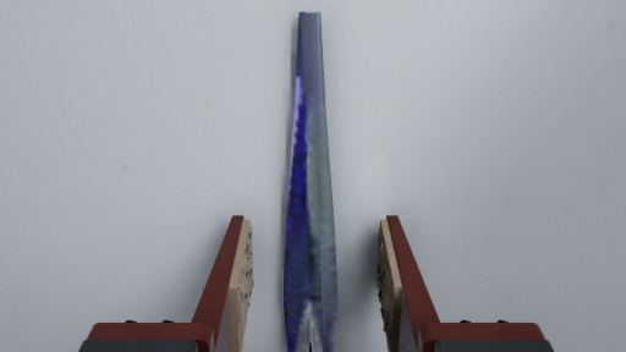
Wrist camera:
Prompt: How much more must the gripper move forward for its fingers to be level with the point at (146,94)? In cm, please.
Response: That'd be 0.7 centimetres.

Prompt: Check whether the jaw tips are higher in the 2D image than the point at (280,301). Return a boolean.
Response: True.

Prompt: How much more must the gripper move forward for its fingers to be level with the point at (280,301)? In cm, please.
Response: That'd be 0.6 centimetres.

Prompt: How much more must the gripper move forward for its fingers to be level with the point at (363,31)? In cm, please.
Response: That'd be 0.6 centimetres.

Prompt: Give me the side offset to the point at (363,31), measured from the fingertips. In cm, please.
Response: Roughly 1.4 centimetres to the right for the point at (363,31).

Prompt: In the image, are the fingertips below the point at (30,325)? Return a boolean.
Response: False.

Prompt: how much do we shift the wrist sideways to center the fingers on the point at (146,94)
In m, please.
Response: Looks like 0.050 metres to the left.

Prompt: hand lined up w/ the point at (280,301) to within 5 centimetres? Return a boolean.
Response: true

